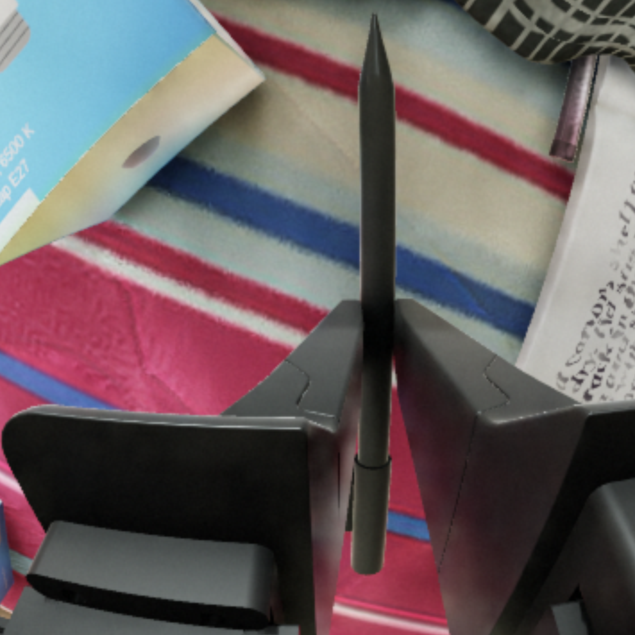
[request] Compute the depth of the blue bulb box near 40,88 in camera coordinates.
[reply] From the viewpoint of this photo, the blue bulb box near 40,88 is 0.07 meters away.
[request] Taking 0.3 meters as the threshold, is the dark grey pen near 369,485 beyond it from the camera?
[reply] No
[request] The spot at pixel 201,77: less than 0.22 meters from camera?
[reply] Yes
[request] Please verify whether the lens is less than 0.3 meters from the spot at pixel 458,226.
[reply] Yes
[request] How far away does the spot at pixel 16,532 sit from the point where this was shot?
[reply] Relative to the camera, the spot at pixel 16,532 sits at a depth of 0.20 meters.
